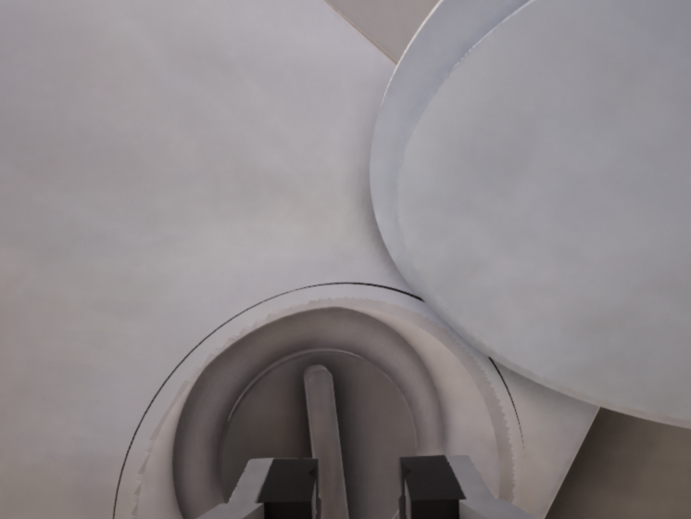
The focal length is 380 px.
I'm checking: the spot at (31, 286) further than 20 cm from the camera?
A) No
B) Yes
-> A)
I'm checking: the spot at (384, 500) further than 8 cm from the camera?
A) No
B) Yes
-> B)
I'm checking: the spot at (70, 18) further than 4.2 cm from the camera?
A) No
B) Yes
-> B)
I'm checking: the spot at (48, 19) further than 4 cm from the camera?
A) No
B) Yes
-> B)
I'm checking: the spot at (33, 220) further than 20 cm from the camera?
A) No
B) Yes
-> A)
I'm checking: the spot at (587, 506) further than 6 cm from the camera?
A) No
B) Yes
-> B)
